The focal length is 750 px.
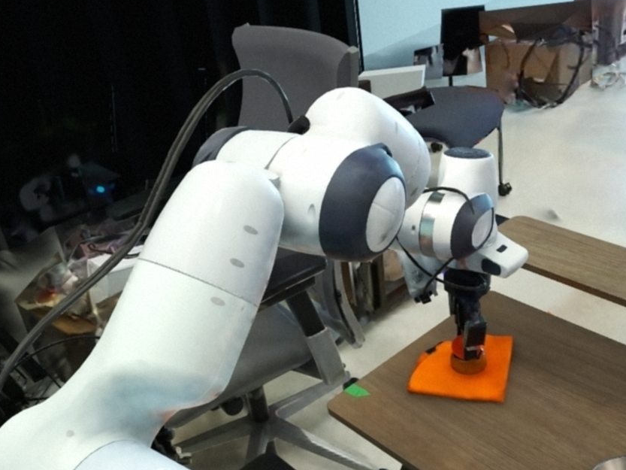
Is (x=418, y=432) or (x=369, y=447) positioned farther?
(x=369, y=447)

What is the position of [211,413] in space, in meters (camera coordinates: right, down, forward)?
(-0.314, 0.553, 2.295)

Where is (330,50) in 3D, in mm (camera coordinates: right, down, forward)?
(36, -392, 1598)

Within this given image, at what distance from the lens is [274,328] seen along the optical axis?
1.80 m

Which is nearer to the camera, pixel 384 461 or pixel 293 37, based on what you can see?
pixel 293 37

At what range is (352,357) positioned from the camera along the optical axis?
2452mm

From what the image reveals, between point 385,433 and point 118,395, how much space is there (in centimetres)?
69.2

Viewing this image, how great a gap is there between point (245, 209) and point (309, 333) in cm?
105.4

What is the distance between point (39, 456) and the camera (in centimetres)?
57.5

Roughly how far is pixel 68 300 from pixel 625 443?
88.7 centimetres

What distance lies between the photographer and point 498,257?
3.615 ft

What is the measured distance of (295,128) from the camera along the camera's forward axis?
752mm

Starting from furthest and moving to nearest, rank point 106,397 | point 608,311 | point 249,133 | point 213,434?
point 608,311 → point 213,434 → point 249,133 → point 106,397

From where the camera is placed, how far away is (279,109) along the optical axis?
1.83 meters

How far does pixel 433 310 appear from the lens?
2.67 m

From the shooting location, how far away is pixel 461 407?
121.9 cm

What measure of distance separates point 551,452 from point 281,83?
1.07 meters
